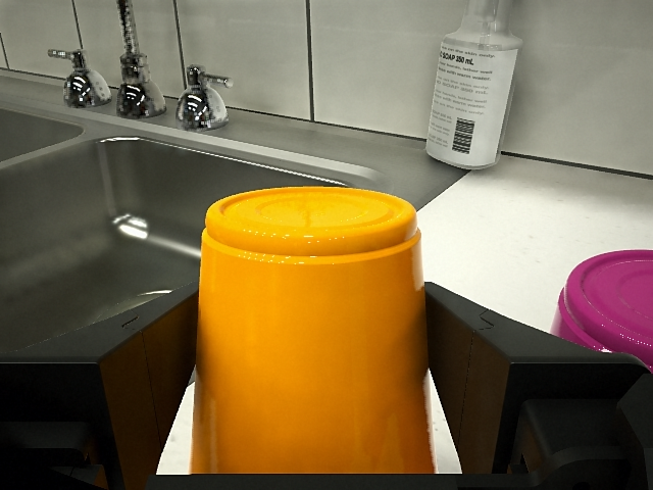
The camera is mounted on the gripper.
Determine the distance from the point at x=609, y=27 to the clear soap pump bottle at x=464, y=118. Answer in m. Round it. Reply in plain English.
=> distance from the point at x=609, y=27 to the clear soap pump bottle at x=464, y=118 is roughly 0.14 meters
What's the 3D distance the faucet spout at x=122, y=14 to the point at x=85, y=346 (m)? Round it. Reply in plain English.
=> The 3D distance between the faucet spout at x=122, y=14 and the point at x=85, y=346 comes to 0.69 meters.
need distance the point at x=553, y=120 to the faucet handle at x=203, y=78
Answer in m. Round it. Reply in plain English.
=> Going straight from the point at x=553, y=120 to the faucet handle at x=203, y=78 covers 0.36 meters.
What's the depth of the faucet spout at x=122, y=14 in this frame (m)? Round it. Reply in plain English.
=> In camera coordinates, the faucet spout at x=122, y=14 has a depth of 0.74 meters.
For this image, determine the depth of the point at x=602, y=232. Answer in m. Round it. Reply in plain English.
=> The point at x=602, y=232 appears at a camera distance of 0.48 meters.
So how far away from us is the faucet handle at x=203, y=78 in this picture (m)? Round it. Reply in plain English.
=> The faucet handle at x=203, y=78 lies at roughly 0.71 meters from the camera.
